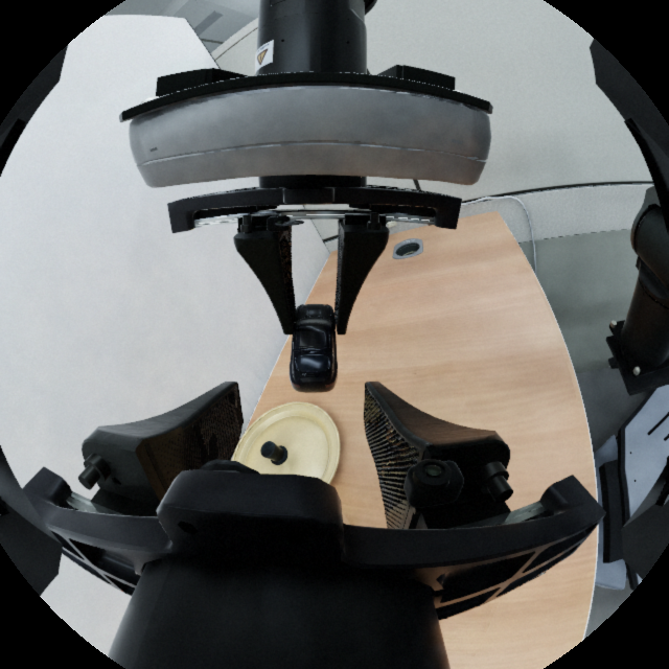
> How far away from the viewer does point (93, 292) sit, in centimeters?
About 21.6 centimeters.
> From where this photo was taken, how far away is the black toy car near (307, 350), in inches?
About 5.8 inches.
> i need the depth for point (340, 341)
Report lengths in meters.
About 0.440 meters.
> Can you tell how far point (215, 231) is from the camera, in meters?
About 0.385 meters.
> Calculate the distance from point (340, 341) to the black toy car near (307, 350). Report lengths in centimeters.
About 29.3 centimeters.
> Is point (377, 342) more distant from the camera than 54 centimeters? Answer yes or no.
No.
